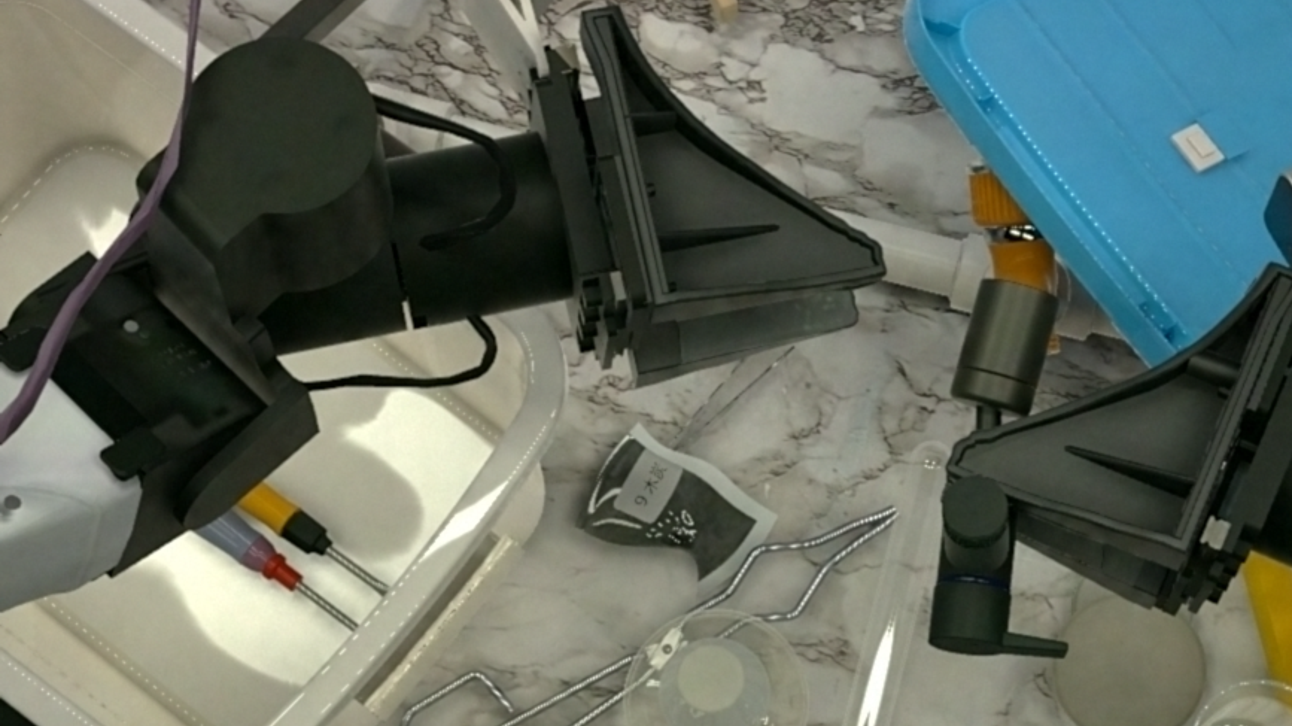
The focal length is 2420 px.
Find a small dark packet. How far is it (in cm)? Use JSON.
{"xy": [617, 507], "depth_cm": 105.0}
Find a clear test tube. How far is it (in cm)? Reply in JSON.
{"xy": [908, 586], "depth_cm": 103.9}
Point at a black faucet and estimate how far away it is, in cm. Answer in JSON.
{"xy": [967, 537], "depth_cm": 72.5}
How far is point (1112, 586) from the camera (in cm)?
80.5
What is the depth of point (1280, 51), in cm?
102.0
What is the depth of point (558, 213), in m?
0.78
